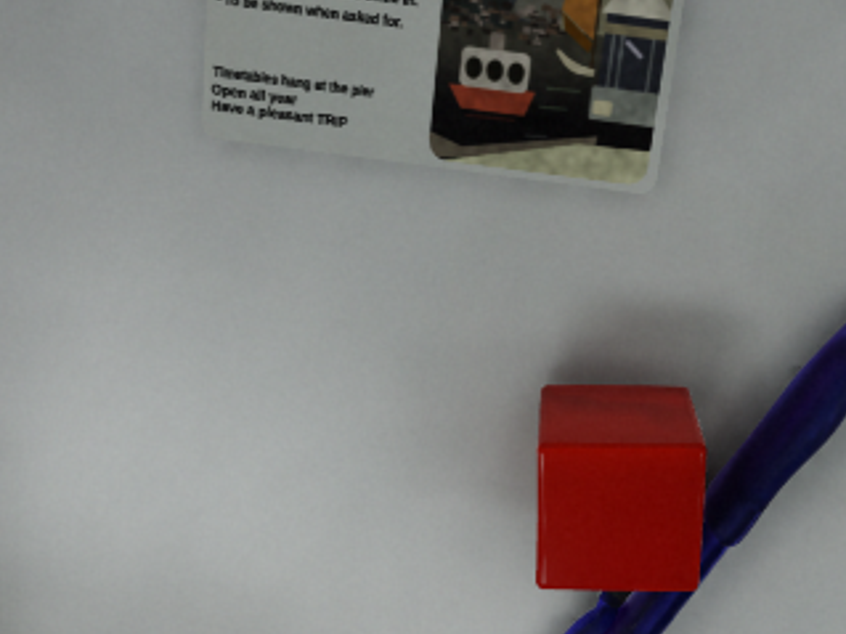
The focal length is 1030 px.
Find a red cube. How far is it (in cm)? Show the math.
Position in the image: (616, 529)
Opposite edges: (621, 384), (621, 590)
Size in the image = 590 - 384 = 206 px
Physical size ≈ 3.9 cm
Depth = focal length × physical size / size in the image = 1030 × 3.9 / 206 = 19.5 cm
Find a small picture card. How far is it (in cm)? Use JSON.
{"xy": [539, 57], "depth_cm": 18.9}
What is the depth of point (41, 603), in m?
0.222
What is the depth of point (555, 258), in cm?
20.1
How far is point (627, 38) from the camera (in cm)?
18.8
